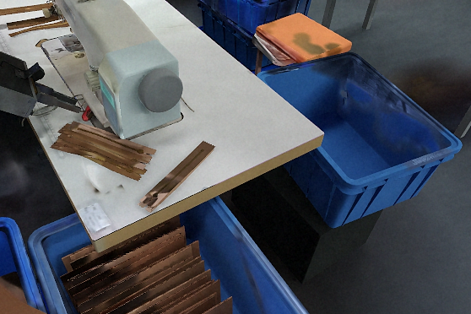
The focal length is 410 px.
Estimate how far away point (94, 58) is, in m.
0.79
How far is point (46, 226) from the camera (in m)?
0.78
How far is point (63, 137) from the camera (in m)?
0.85
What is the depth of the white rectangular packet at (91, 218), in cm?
69.0
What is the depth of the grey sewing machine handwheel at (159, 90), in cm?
69.2
